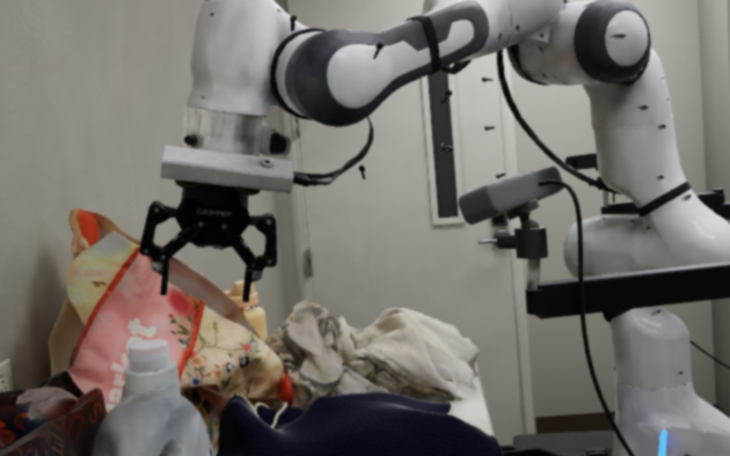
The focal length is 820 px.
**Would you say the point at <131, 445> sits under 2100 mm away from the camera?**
yes

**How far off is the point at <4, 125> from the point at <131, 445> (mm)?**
approximately 734 mm

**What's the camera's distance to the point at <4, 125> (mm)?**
approximately 1364 mm

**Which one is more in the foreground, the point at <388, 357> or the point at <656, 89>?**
the point at <656, 89>

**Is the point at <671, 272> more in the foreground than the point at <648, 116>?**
yes

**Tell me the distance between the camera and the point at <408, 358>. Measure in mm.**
approximately 1566 mm

